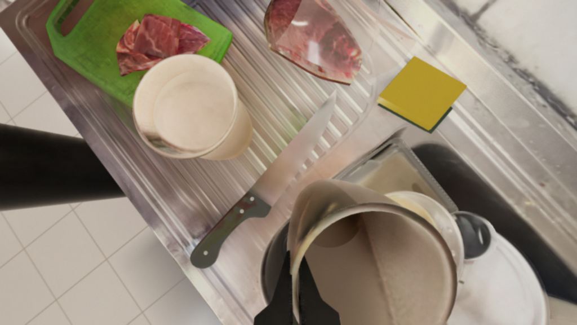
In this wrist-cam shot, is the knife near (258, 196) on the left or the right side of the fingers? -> left
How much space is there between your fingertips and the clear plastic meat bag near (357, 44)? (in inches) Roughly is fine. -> 12
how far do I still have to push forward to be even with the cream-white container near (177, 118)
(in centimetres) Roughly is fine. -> 16
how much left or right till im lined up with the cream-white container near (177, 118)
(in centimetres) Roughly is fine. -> left: 13
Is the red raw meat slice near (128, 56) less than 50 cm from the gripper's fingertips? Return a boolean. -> true
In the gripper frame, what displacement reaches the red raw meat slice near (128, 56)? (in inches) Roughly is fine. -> left: 10, up: 3, forward: 12
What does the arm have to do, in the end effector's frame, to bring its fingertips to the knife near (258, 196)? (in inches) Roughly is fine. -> left: 2, down: 5, forward: 8
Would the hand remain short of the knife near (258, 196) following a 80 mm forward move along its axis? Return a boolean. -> true
